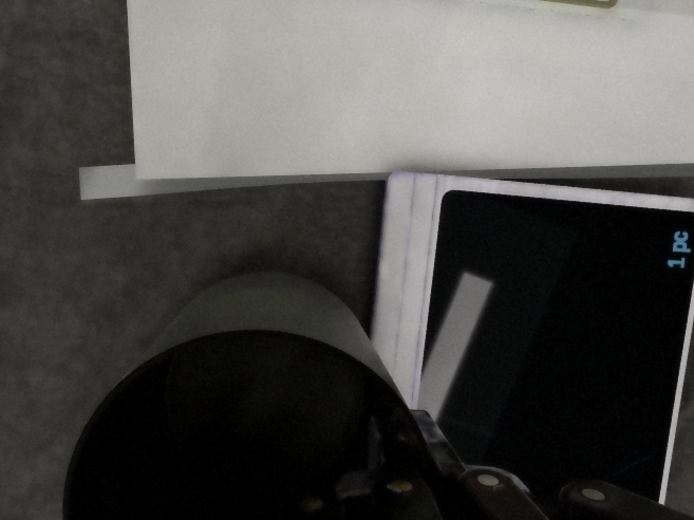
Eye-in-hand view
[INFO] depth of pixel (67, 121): 211 millimetres
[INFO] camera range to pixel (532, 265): 223 millimetres
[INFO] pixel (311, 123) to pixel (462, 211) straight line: 65 millimetres
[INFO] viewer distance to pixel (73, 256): 220 millimetres
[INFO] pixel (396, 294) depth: 221 millimetres
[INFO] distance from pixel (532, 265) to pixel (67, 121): 183 millimetres
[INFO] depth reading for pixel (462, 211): 217 millimetres
